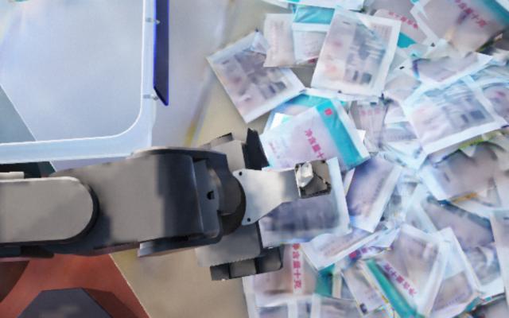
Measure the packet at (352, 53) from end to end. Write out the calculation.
True size ≈ 8.3 cm
Edge pixels: (323, 46), (391, 63)
Size in pixels = √((391 - 323)² + (63 - 46)²) = 70 px
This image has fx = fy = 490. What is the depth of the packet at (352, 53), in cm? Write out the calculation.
Distance from the camera = focal length · true size / size in pixels = 490 · 8.3 / 70 = 58.1 cm
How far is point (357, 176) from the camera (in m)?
0.533
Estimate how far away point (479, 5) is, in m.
0.593
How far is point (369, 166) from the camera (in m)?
0.533
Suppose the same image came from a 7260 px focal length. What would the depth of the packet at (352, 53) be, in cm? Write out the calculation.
Distance from the camera = focal length · true size / size in pixels = 7260 · 8.3 / 70 = 860.8 cm
